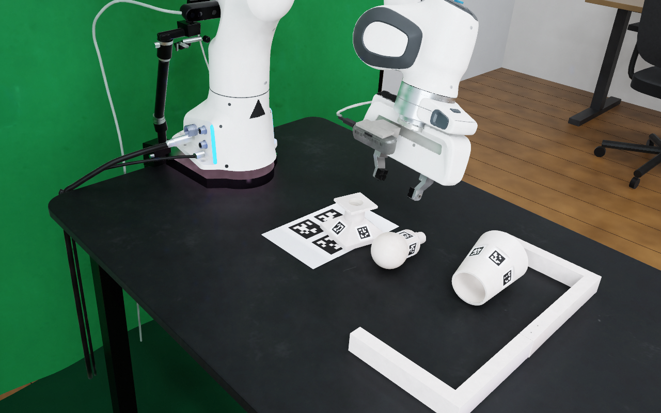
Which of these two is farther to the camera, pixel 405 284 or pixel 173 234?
pixel 173 234

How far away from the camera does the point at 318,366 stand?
788 mm

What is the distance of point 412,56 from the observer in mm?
906

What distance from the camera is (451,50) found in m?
0.892

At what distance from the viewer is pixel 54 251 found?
5.134 ft

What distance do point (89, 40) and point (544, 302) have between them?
1.137m

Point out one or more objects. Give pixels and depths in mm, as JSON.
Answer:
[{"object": "white light bulb", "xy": [402, 243], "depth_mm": 960}, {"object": "white lamp shade", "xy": [483, 260], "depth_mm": 902}]

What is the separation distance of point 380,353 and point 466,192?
1.807 feet

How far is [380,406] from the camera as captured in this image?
2.421 feet

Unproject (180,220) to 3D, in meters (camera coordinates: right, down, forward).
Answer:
(-0.260, 0.024, 1.077)

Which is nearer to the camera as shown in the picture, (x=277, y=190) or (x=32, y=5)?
(x=277, y=190)

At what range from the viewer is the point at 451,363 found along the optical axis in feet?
2.653

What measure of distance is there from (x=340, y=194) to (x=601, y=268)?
47.9cm

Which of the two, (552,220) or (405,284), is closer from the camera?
(405,284)

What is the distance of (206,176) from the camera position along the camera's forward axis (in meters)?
1.182

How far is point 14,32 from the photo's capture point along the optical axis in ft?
4.281

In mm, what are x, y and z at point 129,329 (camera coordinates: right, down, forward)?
(-603, 368, 1864)

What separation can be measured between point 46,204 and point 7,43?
0.391 meters
